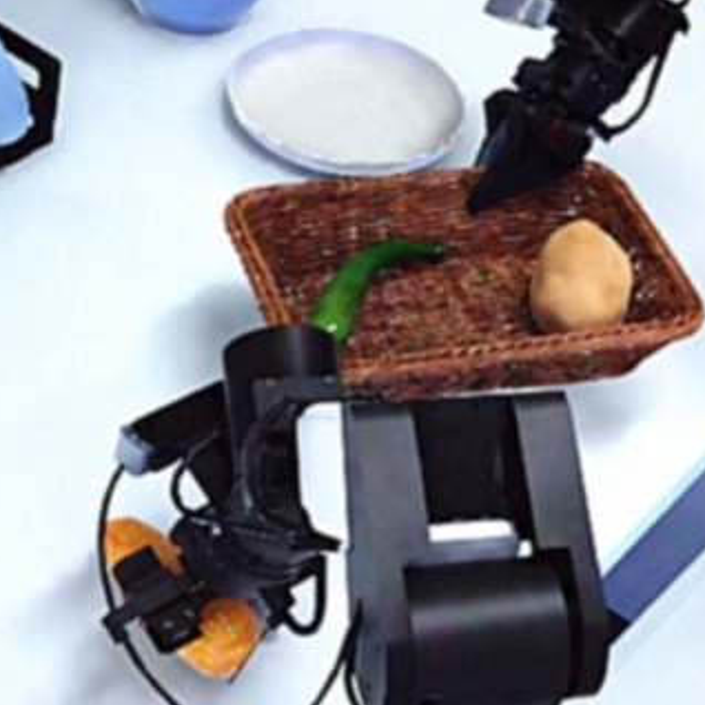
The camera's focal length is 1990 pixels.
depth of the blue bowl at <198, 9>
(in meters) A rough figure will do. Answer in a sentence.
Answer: The depth is 1.6 meters.
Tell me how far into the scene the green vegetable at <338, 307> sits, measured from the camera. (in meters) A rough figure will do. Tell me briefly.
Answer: About 1.3 meters from the camera.
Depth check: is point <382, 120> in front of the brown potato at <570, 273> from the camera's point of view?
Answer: No
